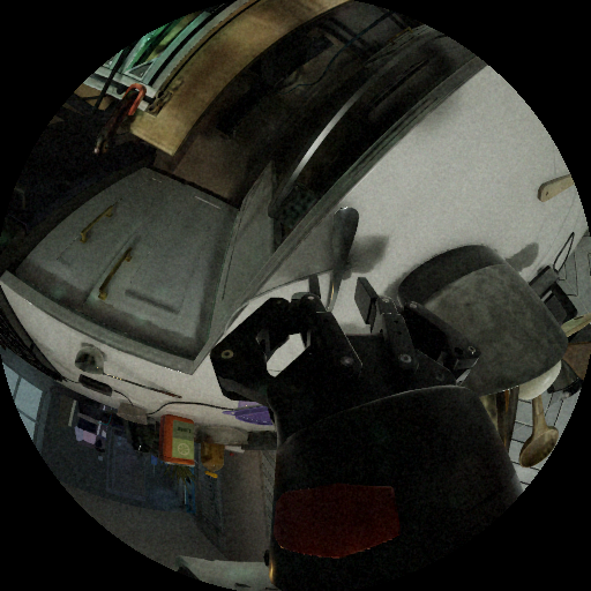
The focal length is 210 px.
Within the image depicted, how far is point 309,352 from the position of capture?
8.5 centimetres

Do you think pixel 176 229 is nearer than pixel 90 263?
No

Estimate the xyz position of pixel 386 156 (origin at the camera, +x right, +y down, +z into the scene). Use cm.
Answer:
(6.3, -9.6, 11.1)

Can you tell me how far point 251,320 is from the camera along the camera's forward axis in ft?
0.330

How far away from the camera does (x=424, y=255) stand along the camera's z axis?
18.0 cm

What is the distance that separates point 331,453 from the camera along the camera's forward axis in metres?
0.034

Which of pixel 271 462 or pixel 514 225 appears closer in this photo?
pixel 514 225

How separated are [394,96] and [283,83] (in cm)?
77.0

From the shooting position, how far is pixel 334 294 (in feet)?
0.632

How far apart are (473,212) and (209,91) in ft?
1.176

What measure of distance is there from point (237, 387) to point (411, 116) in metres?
0.208

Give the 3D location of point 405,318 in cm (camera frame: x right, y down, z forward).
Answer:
(6.9, 1.4, 11.6)

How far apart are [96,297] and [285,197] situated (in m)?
0.419

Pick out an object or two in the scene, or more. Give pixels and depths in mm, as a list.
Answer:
- amber container [216, 458]: 669 mm
- orange canister [180, 440]: 575 mm
- cabinet door [69, 257]: 268 mm

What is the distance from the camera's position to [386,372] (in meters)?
0.074

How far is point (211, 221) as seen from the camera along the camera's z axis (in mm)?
708

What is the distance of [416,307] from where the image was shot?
0.115 m

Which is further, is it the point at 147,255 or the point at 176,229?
the point at 176,229
